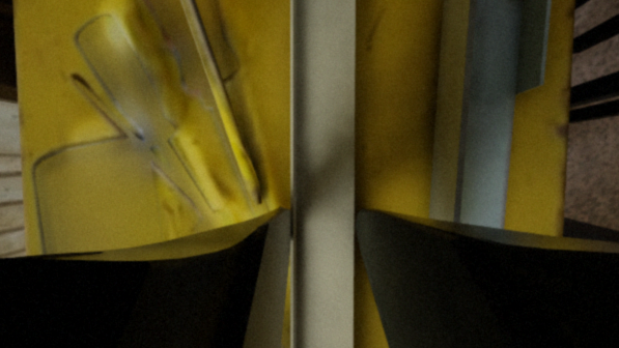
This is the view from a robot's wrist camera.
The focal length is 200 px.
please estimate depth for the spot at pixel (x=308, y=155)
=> I'd estimate 9.8 cm.
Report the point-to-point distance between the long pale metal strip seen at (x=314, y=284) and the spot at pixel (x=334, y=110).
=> approx 8.6 cm
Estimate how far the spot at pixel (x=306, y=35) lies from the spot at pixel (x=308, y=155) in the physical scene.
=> Somewhere around 5.8 cm.
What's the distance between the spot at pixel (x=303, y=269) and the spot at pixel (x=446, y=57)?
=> About 12.5 cm apart.
